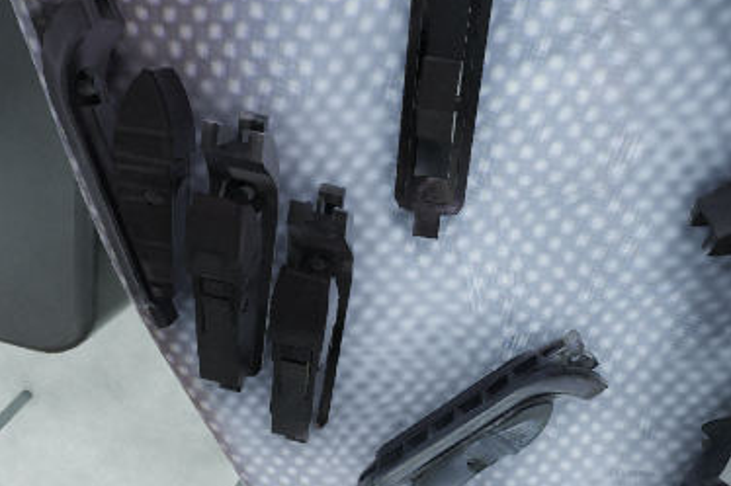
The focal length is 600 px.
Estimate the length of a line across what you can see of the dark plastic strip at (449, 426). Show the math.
Physical size ≈ 7.6 cm
Edge pixels: (359, 470), (595, 357)
Apparent size = √((595 − 359)² + (470 − 357)²) = 262 px
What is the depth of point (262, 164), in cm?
13.5
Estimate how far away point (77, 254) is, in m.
0.679
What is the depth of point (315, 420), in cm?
17.3
